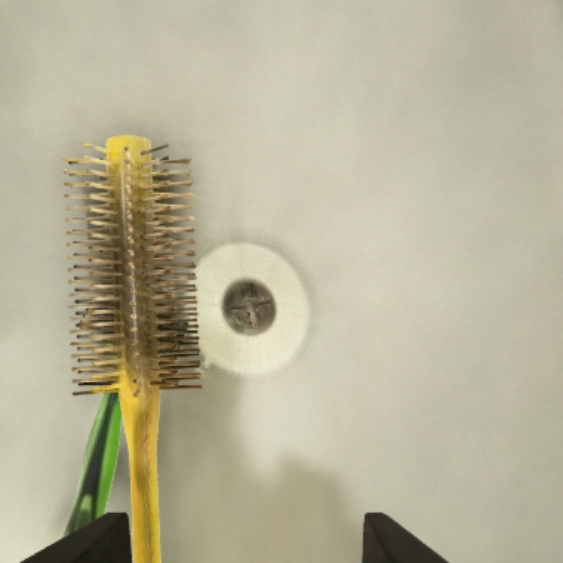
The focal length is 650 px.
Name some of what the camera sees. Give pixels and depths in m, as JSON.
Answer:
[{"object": "yellow round brush", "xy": [132, 270], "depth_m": 0.220}]

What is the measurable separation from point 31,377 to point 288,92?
0.507 feet

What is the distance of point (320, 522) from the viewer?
0.751 feet

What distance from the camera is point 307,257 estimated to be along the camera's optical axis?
246mm

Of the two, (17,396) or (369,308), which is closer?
(369,308)

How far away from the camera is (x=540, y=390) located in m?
0.174

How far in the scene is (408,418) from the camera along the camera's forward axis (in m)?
0.213

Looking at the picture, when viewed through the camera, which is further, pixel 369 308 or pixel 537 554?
pixel 369 308

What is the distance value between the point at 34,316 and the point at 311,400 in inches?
4.63

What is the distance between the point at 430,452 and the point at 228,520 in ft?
0.297

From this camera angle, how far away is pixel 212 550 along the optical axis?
9.81 inches

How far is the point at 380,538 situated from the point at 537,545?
106mm

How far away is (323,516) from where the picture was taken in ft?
0.751

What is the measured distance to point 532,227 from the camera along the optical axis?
0.583 feet

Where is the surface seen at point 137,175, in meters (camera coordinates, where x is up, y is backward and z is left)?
(0.036, -0.222, 0.049)

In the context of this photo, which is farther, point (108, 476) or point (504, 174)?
point (108, 476)

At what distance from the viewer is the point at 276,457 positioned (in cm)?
24.9

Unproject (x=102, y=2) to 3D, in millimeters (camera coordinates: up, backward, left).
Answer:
(92, -217, 59)
